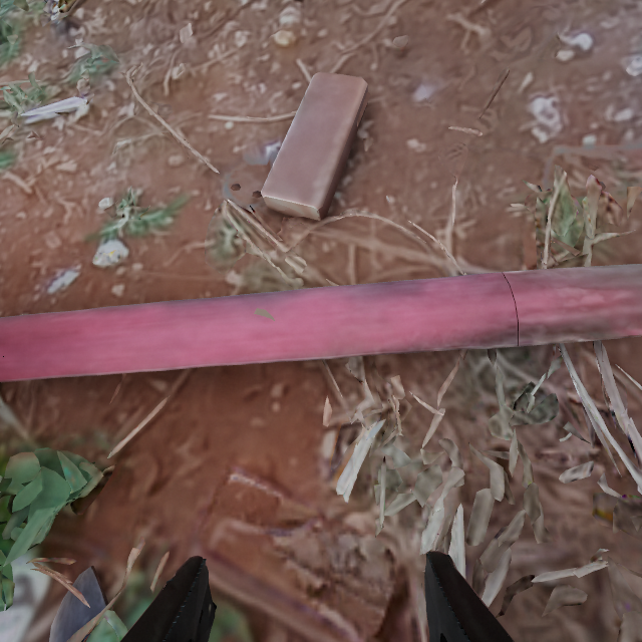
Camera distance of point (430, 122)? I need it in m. approximately 0.277 m
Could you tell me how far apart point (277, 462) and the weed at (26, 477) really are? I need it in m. approximately 0.132 m
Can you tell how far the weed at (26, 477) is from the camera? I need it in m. approximately 0.193 m
